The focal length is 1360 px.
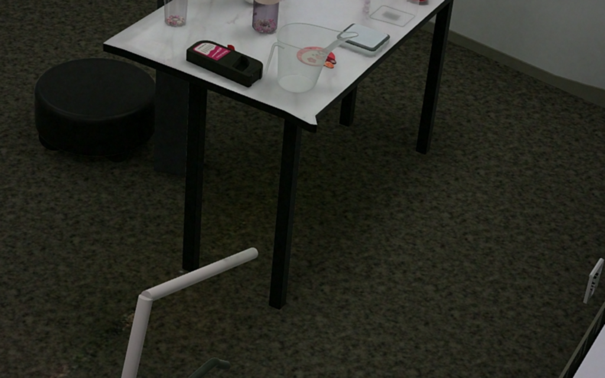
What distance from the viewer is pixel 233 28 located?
4.165 metres

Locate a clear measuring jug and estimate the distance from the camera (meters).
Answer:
[310, 55], 3.796 meters

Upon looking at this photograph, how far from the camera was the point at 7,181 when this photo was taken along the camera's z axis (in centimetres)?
478.4

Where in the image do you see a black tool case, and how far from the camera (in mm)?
(214,54), 3944 mm

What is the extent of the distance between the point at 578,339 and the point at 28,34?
266.4cm

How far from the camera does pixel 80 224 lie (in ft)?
15.120

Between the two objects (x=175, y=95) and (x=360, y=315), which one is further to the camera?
(x=175, y=95)

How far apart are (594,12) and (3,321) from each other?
2.647m

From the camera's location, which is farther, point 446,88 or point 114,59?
point 446,88

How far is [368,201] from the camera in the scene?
4.857 metres

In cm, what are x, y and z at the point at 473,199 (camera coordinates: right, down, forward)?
(61.8, 4.0, 491.9)

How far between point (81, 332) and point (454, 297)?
1.209 m

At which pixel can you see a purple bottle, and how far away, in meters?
(262,16), 4.110 meters

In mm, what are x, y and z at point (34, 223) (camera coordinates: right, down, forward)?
(-905, 117, 4594)

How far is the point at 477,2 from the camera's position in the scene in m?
5.741

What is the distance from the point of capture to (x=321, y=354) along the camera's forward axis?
416.8cm

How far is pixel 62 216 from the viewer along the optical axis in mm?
4639

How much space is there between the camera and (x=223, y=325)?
13.918ft

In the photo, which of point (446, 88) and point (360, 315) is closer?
point (360, 315)

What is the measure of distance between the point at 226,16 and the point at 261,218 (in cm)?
81.5
